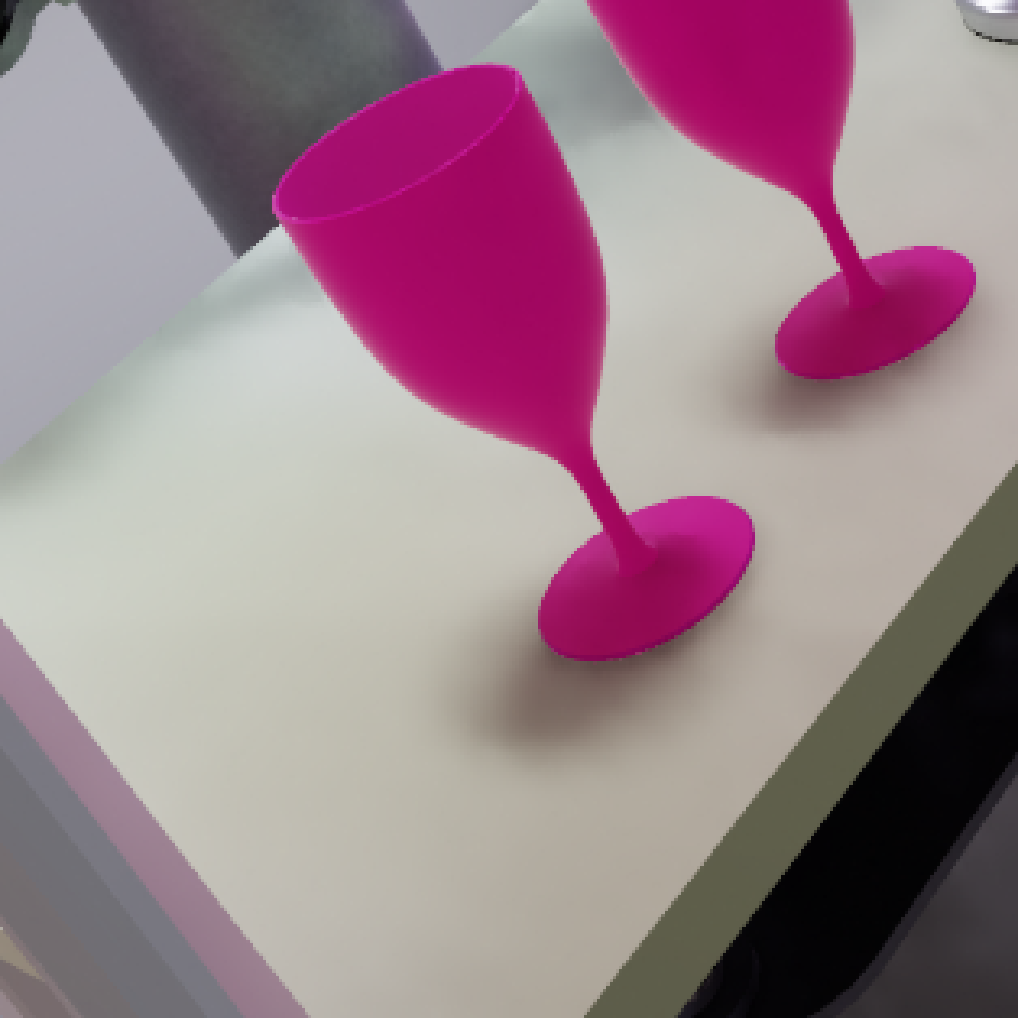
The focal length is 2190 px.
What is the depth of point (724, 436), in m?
0.74
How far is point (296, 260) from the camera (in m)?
1.06
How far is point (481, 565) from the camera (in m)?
0.74
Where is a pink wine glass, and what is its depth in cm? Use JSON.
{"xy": [426, 212], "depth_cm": 59.1}
